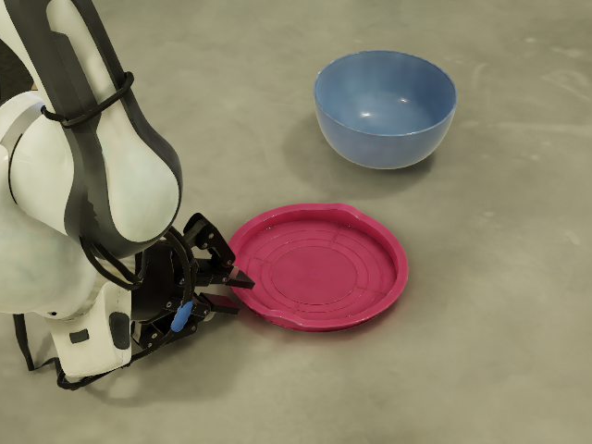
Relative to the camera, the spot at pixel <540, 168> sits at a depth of 175 centimetres.
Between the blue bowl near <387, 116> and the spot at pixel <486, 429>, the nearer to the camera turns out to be the spot at pixel <486, 429>.
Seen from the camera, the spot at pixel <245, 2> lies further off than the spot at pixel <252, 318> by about 40 centimetres.
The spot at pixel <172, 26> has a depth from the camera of 192 centimetres.
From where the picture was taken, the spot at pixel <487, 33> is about 193 centimetres away.
